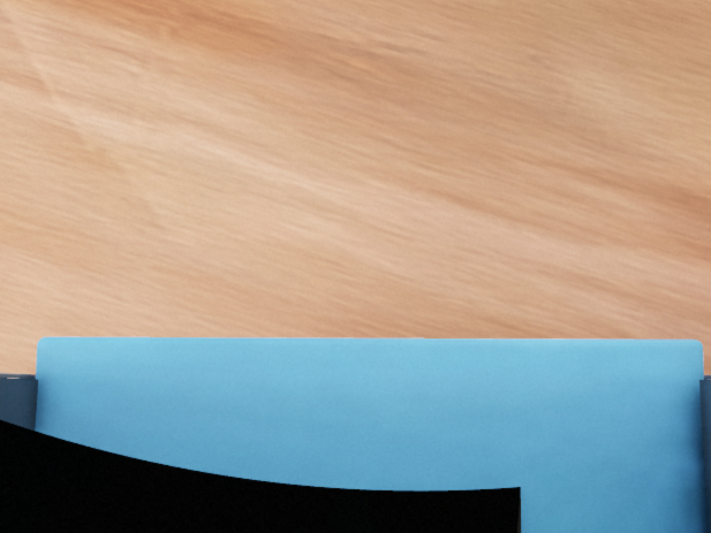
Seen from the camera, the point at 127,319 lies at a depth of 195 mm.
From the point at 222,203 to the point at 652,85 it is 75 mm.
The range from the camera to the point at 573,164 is 197 mm.
